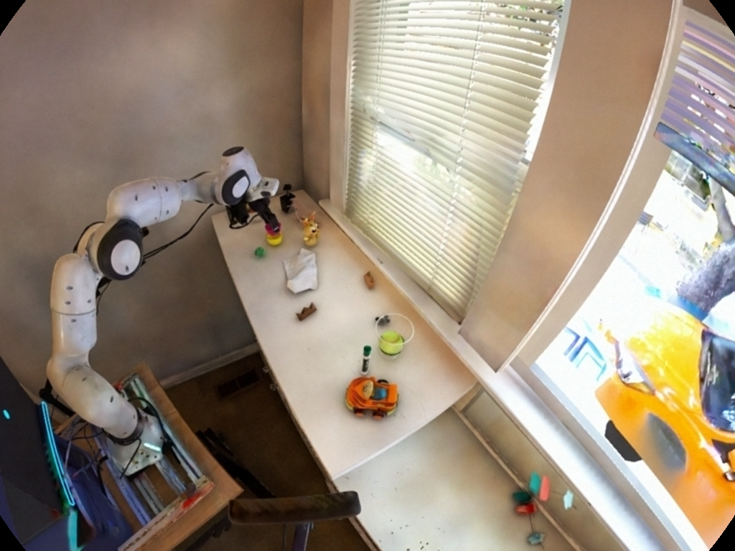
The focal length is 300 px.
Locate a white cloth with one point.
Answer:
[303, 267]

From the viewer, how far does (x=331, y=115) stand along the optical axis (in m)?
0.929

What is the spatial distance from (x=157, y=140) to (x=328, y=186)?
2.363ft

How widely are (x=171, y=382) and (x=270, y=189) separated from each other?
162.8 cm

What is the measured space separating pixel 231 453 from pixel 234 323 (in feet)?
2.547

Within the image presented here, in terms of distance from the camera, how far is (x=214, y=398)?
5.483 feet

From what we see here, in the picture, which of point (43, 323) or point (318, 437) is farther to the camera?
point (43, 323)

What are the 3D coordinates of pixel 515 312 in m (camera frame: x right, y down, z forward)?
(0.309, 0.077, 0.577)

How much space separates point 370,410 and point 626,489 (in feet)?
2.321

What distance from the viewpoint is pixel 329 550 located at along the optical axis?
3.610ft

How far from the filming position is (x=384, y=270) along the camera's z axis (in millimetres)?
930

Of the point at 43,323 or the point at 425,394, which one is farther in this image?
the point at 43,323

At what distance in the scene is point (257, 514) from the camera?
275 mm

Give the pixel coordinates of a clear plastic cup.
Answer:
(398, 324)

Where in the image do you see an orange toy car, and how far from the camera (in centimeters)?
[371,396], 67.1 centimeters

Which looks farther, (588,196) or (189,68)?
(189,68)

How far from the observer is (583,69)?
0.282 meters

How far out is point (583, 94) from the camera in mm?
303

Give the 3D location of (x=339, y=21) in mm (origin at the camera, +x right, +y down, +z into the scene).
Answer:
(-82, -758, 675)

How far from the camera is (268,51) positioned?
891 millimetres
